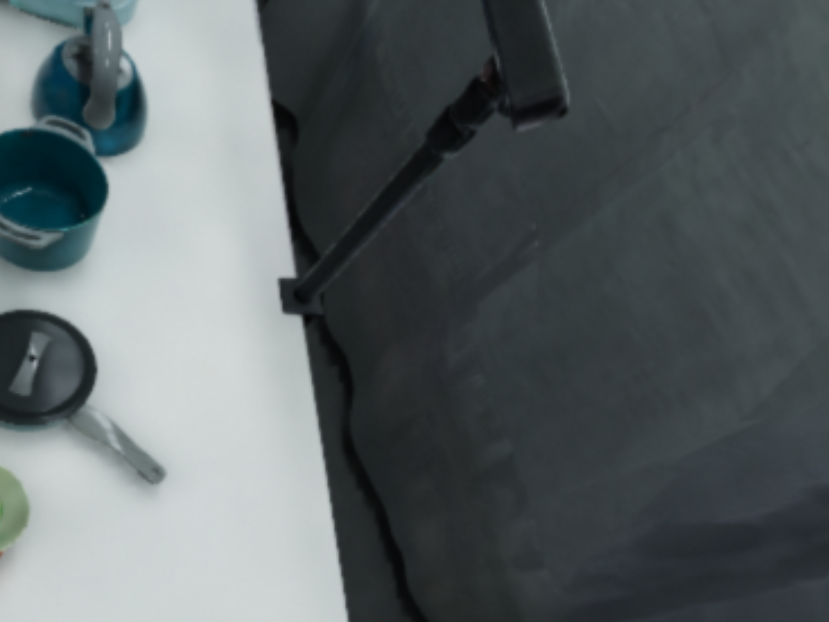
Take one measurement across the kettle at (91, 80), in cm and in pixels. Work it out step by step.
Physical size ≈ 12.1 cm
Edge pixels: (29, 106), (135, 63)
Size in the image = √((135 - 29)² + (106 - 63)²) = 114 px
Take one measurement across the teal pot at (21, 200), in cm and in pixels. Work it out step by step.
Physical size ≈ 14.4 cm
Edge pixels: (41, 118), (41, 271)
Size in the image = 271 - 118 = 153 px
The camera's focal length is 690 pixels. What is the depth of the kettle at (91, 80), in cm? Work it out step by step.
Distance = focal length × physical size / size in the image = 690 × 12.1 / 114 = 73.2 cm
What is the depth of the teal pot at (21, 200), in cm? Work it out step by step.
Distance = focal length × physical size / size in the image = 690 × 14.4 / 153 = 64.9 cm
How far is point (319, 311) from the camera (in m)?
0.798
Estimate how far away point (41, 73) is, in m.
0.719
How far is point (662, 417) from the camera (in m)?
0.928
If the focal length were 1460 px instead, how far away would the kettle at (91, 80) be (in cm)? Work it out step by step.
Distance = focal length × physical size / size in the image = 1460 × 12.1 / 114 = 155.0 cm
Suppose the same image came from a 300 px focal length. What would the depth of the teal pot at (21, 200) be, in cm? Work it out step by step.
Distance = focal length × physical size / size in the image = 300 × 14.4 / 153 = 28.2 cm
